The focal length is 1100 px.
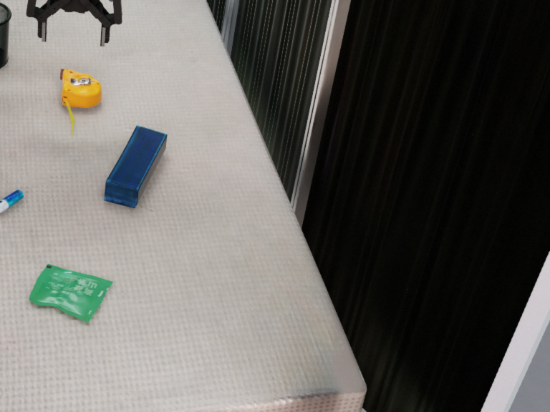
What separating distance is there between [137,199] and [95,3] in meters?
0.314

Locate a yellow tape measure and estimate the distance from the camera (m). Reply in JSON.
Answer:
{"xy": [76, 96], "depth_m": 1.850}

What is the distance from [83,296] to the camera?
1.531 metres

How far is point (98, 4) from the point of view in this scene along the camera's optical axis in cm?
173.6

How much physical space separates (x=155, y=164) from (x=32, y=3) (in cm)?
31.3

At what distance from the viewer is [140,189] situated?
1688 millimetres

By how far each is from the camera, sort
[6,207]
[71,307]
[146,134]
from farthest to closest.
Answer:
1. [146,134]
2. [6,207]
3. [71,307]

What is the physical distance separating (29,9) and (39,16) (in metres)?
0.020

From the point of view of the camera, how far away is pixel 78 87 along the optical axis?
1.857 m

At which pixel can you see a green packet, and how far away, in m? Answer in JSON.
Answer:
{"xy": [80, 291], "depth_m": 1.536}

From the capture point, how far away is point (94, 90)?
1.862 metres

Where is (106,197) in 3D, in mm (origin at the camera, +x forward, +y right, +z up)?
(1695, -260, 14)

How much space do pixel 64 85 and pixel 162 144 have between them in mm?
219

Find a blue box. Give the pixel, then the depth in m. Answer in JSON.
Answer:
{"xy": [145, 149], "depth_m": 1.750}

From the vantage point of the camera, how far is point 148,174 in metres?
1.719

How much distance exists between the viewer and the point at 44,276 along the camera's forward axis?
155.3cm

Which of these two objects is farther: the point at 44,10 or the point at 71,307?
the point at 44,10

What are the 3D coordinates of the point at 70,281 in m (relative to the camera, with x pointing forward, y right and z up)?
(1.550, -0.288, -0.106)

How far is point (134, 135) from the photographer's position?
1772 millimetres

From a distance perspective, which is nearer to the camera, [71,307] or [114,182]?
[71,307]
